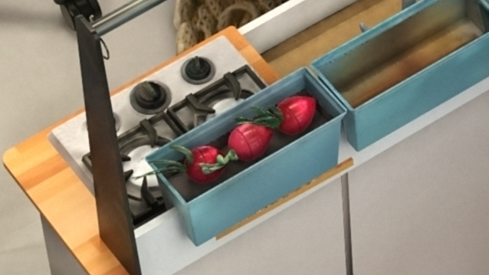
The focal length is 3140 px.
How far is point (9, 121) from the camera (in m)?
5.146
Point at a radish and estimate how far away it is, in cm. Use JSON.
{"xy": [195, 158], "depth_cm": 415.4}
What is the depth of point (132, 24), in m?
5.247
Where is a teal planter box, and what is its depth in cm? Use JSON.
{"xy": [398, 90], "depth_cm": 421.3}
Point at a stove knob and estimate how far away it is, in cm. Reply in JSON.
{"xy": [155, 93], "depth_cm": 438.2}
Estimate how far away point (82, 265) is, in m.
4.266
